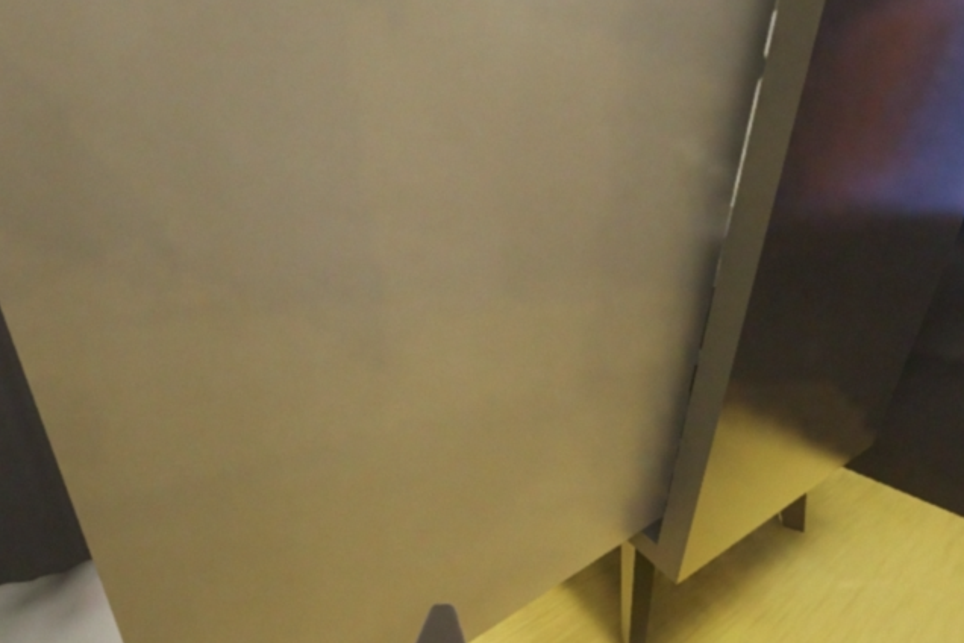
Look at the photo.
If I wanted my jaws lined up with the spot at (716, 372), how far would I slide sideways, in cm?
Looks like 13.3cm to the right.
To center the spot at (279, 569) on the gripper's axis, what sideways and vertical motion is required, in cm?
You'd move 5.1cm to the left and 1.5cm down.
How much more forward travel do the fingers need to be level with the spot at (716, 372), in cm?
Around 10.8cm forward.
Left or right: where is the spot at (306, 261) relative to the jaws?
Easy: left.
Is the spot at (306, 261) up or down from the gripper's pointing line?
The gripper should go up.
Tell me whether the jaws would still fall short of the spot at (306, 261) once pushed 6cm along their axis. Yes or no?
no
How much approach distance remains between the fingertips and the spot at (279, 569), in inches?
Approximately 1.2in.
